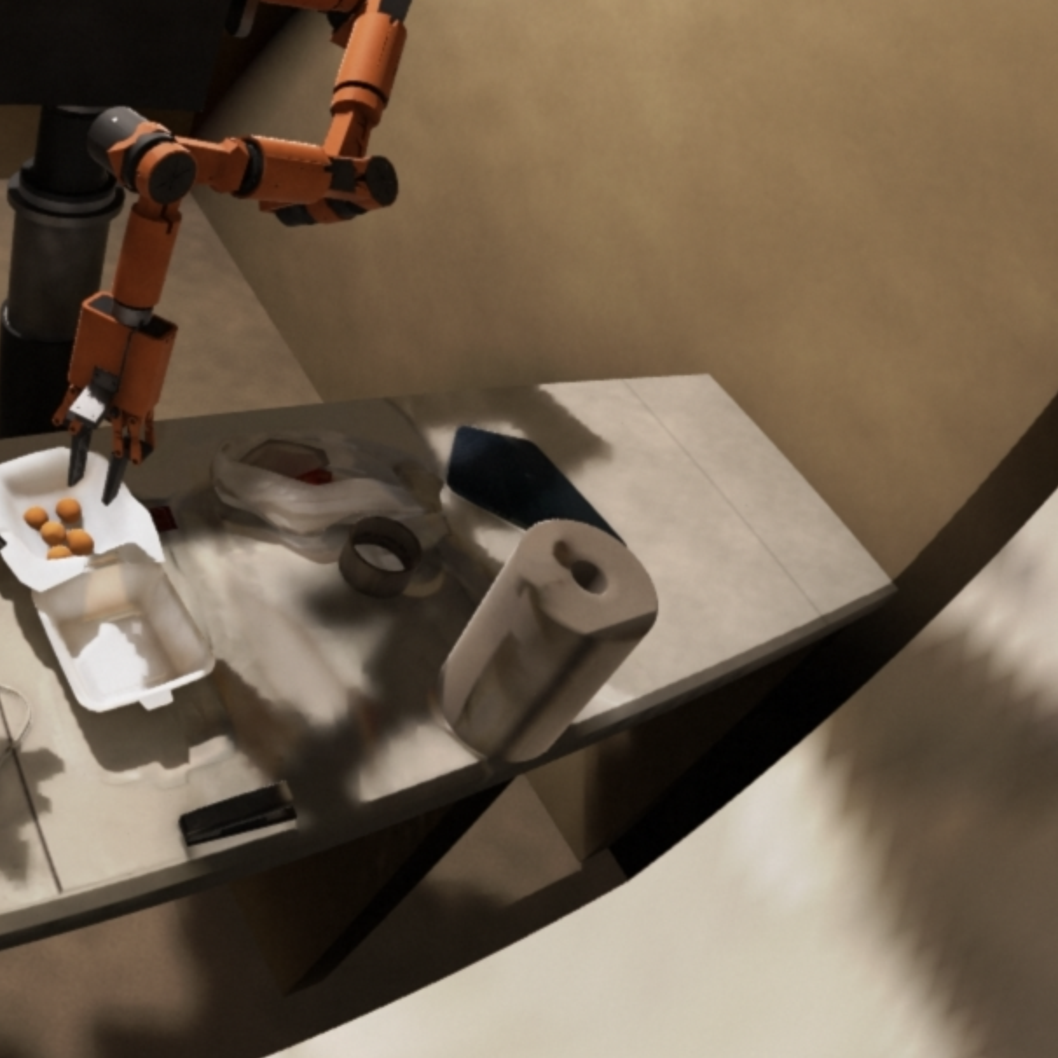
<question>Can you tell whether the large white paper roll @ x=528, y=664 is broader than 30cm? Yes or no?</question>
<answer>No.</answer>
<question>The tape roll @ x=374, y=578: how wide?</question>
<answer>8.4cm.</answer>
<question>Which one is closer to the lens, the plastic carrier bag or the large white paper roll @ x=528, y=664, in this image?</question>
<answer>The large white paper roll.</answer>
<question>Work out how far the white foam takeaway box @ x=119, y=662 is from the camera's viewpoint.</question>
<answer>84.2cm.</answer>
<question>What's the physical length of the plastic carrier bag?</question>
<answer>27.0cm.</answer>
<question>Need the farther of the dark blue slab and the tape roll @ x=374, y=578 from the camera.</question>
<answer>The dark blue slab.</answer>
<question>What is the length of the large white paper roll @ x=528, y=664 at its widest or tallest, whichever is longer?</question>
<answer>25.3cm.</answer>
